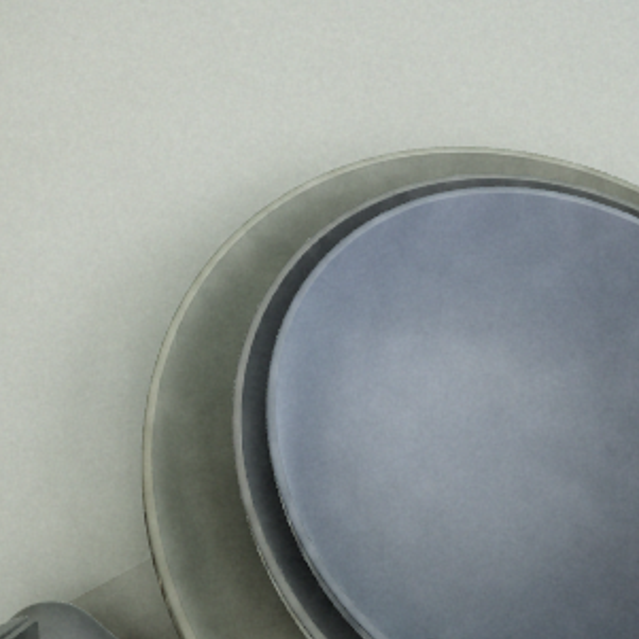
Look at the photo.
| farthest of the surface at [94, 550] and the surface at [442, 56] | surface at [442, 56] |
| farthest of the surface at [264, 164] and the blue-grey bowl located at [429, 400] | surface at [264, 164] |
| estimated 3D distance, the blue-grey bowl located at [429, 400] to the surface at [94, 550] (inches) | 5 |
